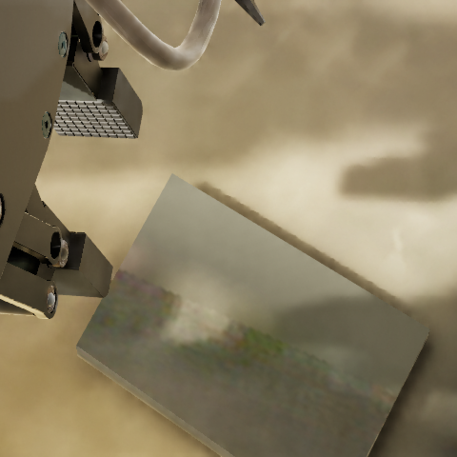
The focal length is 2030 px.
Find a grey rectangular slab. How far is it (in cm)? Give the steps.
Pixel: (203, 361)
Edges: (119, 267), (382, 426)
Size in the image = √((382 - 119)² + (426 - 267)²) = 307 px
Actual size ≈ 7.0 cm
Distance from the camera = focal length × actual size / size in the image = 2030 × 7.0 / 307 = 46.3 cm
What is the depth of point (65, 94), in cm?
40.6
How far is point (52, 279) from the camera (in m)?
0.401
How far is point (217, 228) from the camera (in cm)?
47.4
